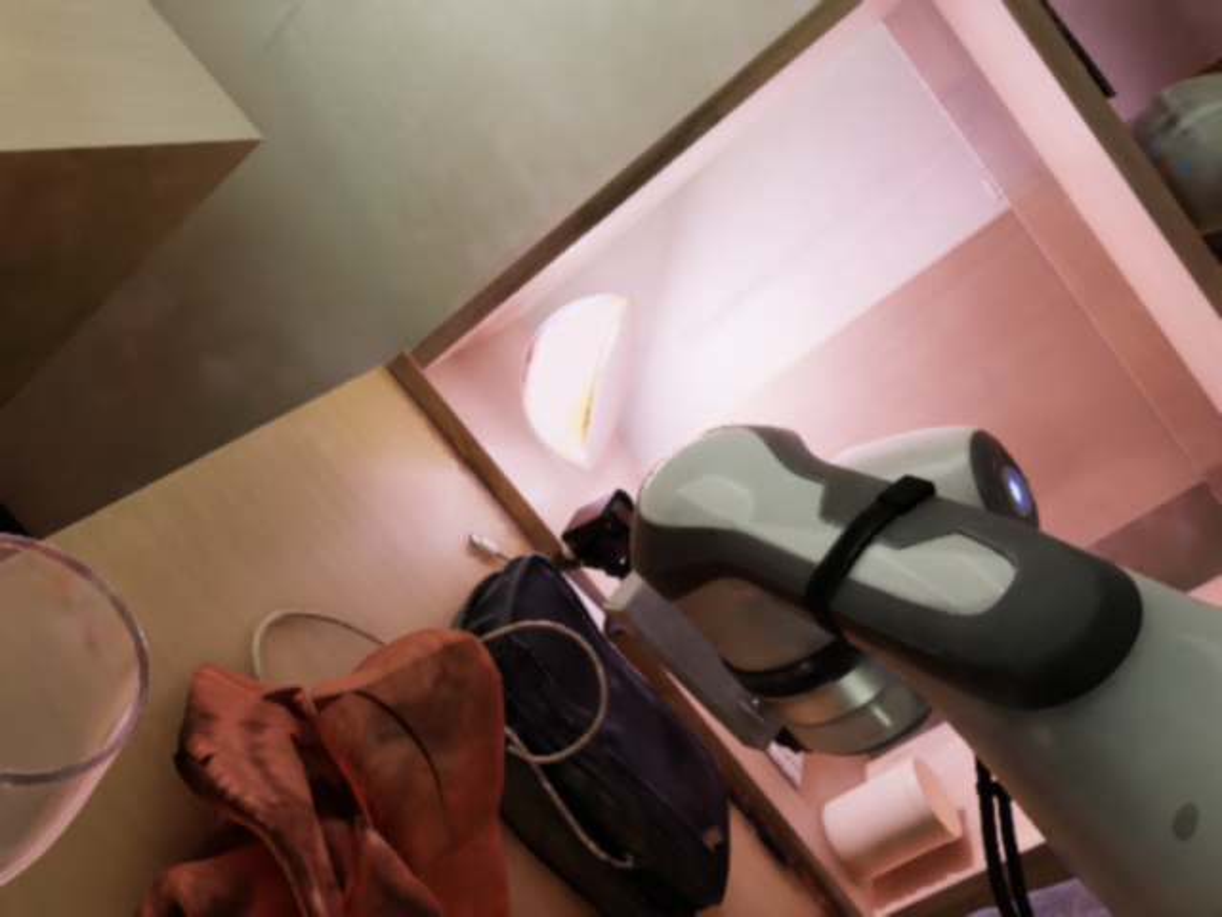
Measured end to end, the white cylindrical container located at column 896, row 816 is approximately 11 cm.
The white lamp located at column 564, row 411 has a depth from the camera of 79 cm.
The camera sees the white cylindrical container located at column 896, row 816 at a depth of 83 cm.
